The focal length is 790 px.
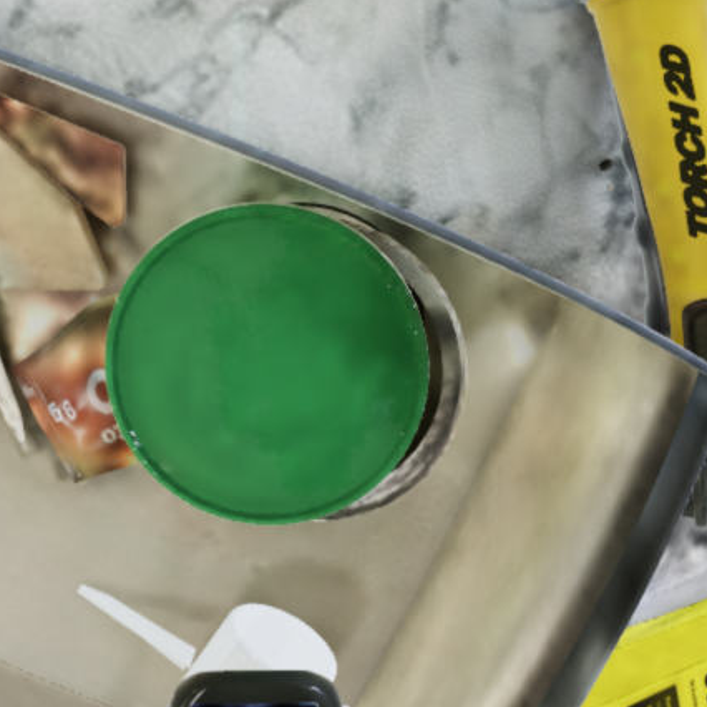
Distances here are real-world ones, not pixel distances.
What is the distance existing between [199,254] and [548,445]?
0.418 ft

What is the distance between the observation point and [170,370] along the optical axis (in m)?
0.21

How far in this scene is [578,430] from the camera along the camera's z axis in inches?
9.23

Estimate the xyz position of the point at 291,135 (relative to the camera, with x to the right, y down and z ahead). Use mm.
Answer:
(-21, -74, 263)

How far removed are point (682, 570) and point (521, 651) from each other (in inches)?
5.44

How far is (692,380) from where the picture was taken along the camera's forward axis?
0.590 feet

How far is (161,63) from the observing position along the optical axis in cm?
25.3

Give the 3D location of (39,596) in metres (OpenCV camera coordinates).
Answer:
(-0.124, 0.100, 0.293)

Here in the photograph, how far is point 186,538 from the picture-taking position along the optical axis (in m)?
0.29

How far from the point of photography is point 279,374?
0.676ft

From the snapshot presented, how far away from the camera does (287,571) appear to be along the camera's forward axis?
11.75 inches

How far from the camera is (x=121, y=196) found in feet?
0.83

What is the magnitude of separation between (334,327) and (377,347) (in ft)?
0.04

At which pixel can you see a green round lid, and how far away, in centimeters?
(228,377), 20.7 centimeters

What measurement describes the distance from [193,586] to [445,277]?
5.97 inches
